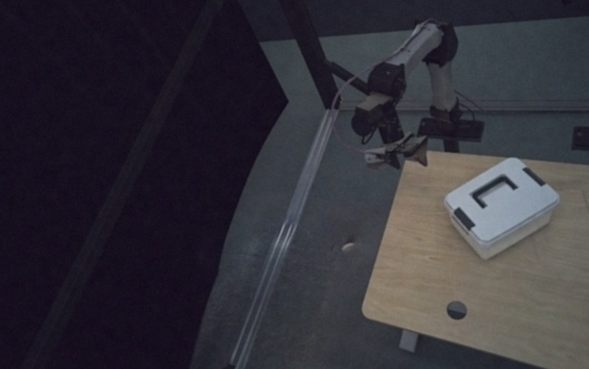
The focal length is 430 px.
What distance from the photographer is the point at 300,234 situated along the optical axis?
2.193m

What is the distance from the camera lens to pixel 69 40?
1.455 metres

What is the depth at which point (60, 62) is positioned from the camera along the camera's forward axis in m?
1.432

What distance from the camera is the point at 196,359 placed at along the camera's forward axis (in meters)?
2.020

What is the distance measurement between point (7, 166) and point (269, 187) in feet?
4.498

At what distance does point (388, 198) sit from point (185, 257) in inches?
39.77

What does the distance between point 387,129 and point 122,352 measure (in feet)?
4.336

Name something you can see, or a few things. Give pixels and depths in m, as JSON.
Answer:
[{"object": "white box lid", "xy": [489, 206], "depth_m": 1.135}]

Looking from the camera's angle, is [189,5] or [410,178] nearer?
[410,178]

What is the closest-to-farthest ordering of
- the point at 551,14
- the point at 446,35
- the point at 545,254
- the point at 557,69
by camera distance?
the point at 446,35 → the point at 545,254 → the point at 557,69 → the point at 551,14

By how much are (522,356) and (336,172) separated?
140.3 cm

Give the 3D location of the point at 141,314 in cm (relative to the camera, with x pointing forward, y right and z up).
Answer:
(174.6, -61.9, -52.4)

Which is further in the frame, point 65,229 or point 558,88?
point 558,88

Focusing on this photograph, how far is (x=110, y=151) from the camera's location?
161.1 centimetres

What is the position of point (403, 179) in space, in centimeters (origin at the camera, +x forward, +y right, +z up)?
(143.5, 36.5, 1.6)

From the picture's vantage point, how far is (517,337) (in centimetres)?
107.5

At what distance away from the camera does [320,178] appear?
2344 mm

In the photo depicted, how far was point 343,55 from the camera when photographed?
111.34 inches
